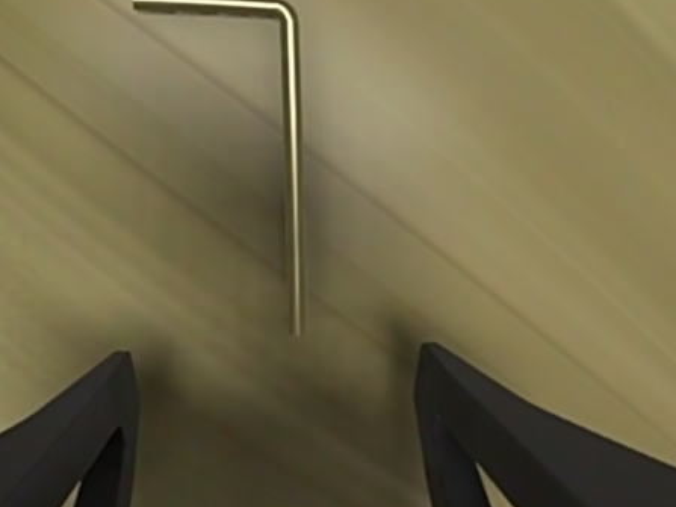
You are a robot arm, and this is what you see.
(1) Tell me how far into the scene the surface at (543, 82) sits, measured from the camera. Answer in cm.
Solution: Around 14.6 cm.
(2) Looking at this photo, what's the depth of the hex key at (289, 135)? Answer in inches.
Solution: Around 5.3 in.
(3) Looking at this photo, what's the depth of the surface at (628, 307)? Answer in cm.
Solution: Around 16.1 cm.
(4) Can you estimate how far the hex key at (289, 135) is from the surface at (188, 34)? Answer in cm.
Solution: Around 3.4 cm.
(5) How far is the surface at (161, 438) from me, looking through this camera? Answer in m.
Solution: Around 0.150 m.
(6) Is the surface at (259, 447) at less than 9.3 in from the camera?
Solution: Yes.
